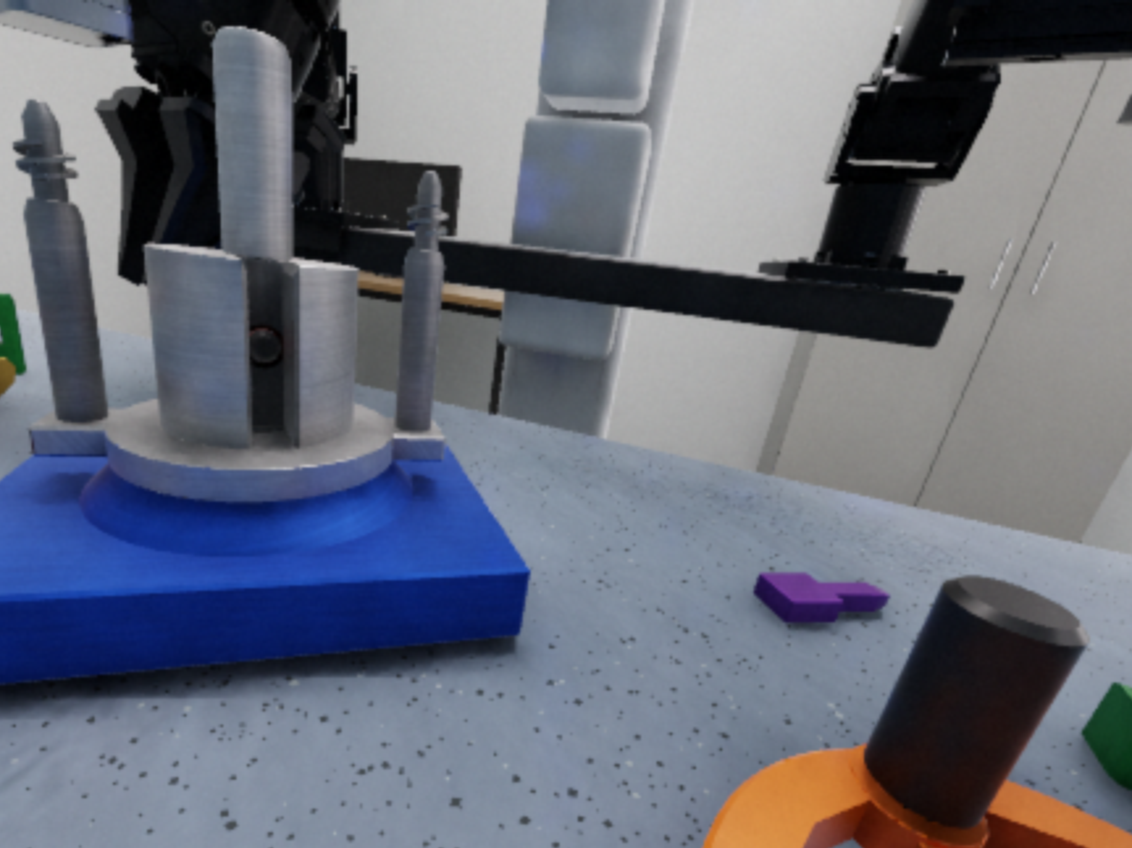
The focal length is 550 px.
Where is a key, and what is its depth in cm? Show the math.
Location: (781, 592)
Opposite edges: (756, 597), (890, 597)
Span in pixels = 890 - 756 = 134 px
Physical span ≈ 4.7 cm
Distance from the camera = focal length * physical span / span in pixels = 550 * 4.7 / 134 = 19.3 cm
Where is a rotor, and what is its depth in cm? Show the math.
Location: (258, 232)
Opposite edges: (250, 29), (250, 448)
Span in pixels = 448 - 29 = 419 px
Physical span ≈ 9.9 cm
Distance from the camera = focal length * physical span / span in pixels = 550 * 9.9 / 419 = 13.0 cm
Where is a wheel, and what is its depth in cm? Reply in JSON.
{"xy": [928, 781], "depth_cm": 8.1}
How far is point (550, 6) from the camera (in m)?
0.491
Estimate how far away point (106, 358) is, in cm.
40.6
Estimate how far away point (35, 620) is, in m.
0.113
